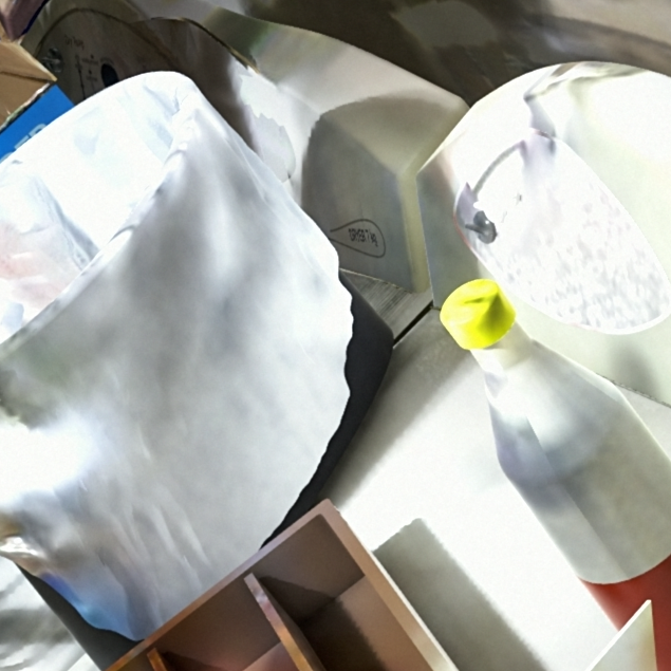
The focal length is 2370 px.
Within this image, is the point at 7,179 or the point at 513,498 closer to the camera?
the point at 513,498

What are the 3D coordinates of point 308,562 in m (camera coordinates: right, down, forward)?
(-0.016, 0.136, 1.414)

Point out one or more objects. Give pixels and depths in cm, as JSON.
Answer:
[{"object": "bottle", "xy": [554, 466], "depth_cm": 113.3}]

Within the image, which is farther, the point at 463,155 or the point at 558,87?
the point at 463,155

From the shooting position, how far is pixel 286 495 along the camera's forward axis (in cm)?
148.8

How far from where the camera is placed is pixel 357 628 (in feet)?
4.582

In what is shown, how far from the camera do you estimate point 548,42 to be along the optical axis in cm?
211.9

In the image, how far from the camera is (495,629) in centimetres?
133.8

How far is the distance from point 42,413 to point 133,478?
0.074 meters

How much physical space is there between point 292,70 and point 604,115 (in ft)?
1.385

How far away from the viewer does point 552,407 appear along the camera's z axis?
1.127 metres

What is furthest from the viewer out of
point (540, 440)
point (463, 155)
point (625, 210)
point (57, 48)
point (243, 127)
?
point (57, 48)

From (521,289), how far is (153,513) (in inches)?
11.03

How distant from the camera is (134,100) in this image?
1.520 meters

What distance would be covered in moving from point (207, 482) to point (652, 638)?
45.5 cm

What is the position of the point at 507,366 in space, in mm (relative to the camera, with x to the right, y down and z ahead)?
(82, 15, 1123)

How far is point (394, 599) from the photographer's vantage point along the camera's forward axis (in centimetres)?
129.8

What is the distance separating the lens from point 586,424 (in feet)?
3.710
